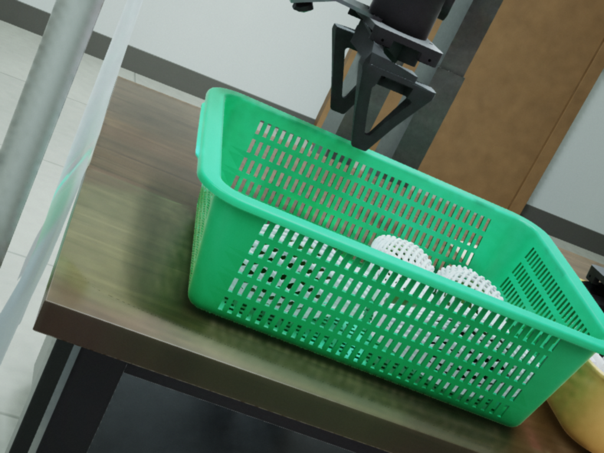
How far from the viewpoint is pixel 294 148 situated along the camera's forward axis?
1262mm

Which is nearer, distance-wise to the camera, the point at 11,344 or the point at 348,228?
the point at 348,228

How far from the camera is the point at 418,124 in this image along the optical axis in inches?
59.95

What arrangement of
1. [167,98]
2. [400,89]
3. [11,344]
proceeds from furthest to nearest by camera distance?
[11,344] → [167,98] → [400,89]

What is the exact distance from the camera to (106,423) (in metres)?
1.470

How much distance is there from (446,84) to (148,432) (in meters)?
0.653

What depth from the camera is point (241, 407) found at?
79.6 centimetres

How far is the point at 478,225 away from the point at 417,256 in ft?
1.421

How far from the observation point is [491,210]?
38.92 inches

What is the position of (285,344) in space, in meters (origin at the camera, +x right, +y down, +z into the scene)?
(-0.013, 0.088, 0.785)

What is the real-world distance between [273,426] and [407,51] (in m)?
0.883

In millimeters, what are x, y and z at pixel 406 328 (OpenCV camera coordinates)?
(77, 75, 770)

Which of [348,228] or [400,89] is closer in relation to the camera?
[400,89]

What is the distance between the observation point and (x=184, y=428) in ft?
5.067

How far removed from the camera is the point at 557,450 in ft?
2.718

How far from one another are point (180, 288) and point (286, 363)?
0.101 m

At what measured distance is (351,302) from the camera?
0.759m

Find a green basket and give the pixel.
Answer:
(524, 261)
